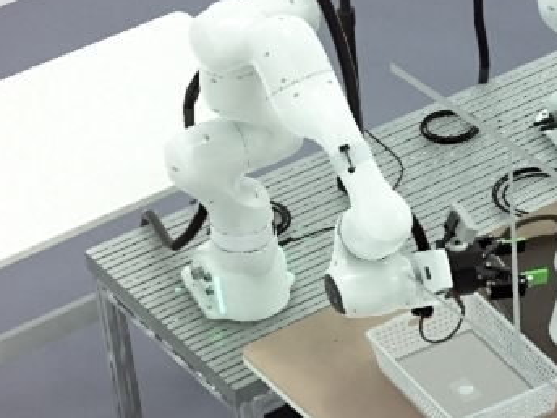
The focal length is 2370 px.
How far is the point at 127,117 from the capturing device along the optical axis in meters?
4.907

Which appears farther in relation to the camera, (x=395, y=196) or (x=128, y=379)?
(x=128, y=379)

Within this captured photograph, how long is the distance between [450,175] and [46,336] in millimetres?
990

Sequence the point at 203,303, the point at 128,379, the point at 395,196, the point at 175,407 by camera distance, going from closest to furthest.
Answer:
the point at 395,196, the point at 203,303, the point at 128,379, the point at 175,407

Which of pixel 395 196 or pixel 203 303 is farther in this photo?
pixel 203 303

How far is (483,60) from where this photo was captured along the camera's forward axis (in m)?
4.854

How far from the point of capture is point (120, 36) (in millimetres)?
5190

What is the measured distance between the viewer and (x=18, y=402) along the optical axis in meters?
5.364

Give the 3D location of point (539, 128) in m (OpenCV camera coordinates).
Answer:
(0.511, -0.157, 4.623)

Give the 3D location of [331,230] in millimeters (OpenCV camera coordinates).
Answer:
(100, 41, 4495)

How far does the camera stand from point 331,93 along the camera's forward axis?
3.733m

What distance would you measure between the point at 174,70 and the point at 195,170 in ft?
3.326

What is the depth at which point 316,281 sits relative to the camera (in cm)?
437.1

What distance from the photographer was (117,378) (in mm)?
4631

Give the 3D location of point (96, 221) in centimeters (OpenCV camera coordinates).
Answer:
(-35.3, 2.4, 461.0)

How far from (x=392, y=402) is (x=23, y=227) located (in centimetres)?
105.2

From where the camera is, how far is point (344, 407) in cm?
385.0

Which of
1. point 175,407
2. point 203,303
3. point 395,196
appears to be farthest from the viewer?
point 175,407

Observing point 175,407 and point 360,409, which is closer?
point 360,409

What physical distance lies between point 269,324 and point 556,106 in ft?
2.641

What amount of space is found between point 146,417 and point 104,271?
890 millimetres

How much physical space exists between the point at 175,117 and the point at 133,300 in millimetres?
623

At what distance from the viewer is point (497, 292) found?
374.3cm
